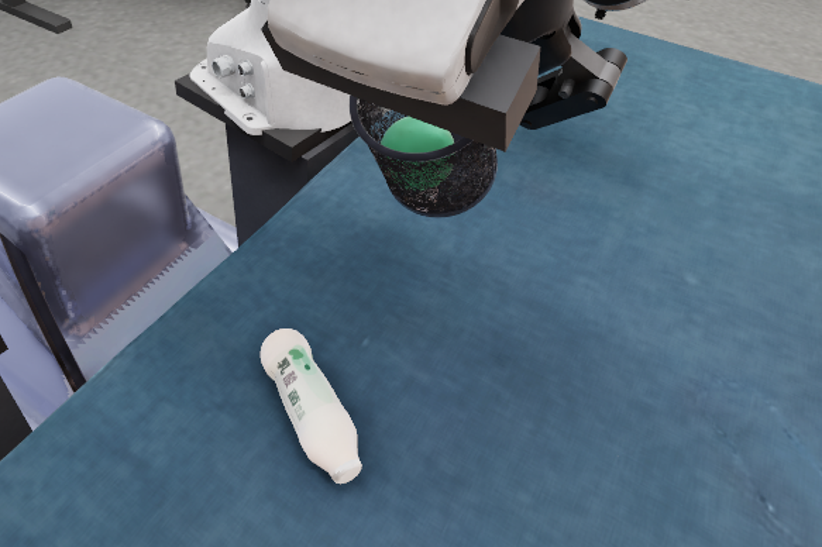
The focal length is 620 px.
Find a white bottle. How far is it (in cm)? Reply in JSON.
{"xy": [303, 381], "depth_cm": 44.3}
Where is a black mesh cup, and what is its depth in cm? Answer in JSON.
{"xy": [461, 189], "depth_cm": 40.7}
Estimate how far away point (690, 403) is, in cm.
48.0
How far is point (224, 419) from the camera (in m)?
0.46
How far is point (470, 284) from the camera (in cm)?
56.5
